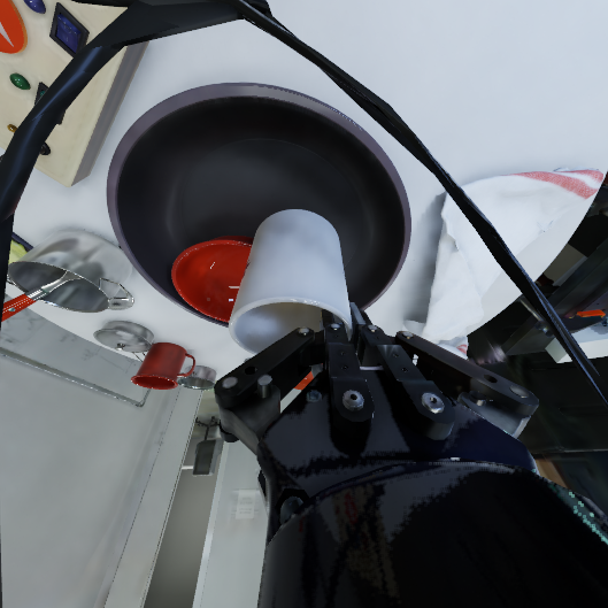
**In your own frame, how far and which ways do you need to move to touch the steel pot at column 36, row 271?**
36.8 centimetres to the left, 0.2 centimetres up, 11.5 centimetres forward

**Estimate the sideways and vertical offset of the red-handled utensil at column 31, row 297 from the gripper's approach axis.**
36.0 centimetres to the left, 2.4 centimetres down

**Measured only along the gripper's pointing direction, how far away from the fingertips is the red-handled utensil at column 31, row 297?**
9.3 centimetres

